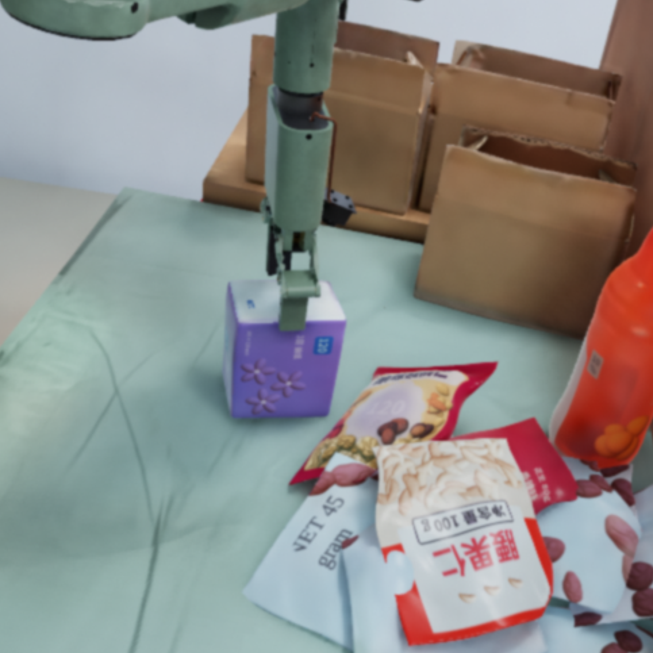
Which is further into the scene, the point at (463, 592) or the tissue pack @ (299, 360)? The tissue pack @ (299, 360)
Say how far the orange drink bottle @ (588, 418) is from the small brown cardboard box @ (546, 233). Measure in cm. 24.7 centimeters
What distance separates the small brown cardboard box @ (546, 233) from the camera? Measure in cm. 102.6 centimeters
